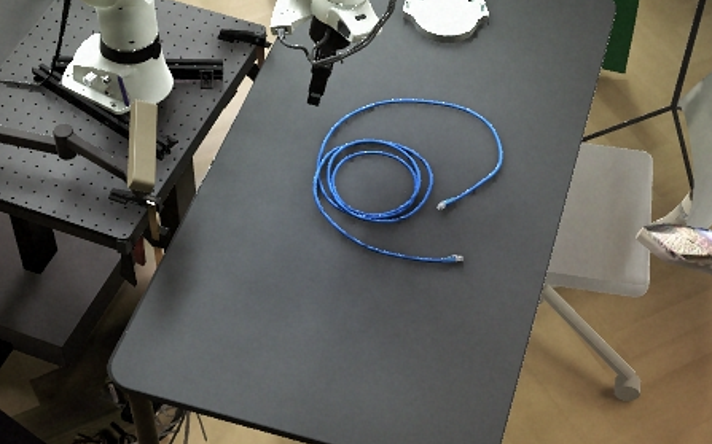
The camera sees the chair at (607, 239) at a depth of 9.6 ft.
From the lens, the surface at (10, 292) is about 10.6 ft away.
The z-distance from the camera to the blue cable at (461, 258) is 8.1 ft.
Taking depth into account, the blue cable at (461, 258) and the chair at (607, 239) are 1.9 ft apart.
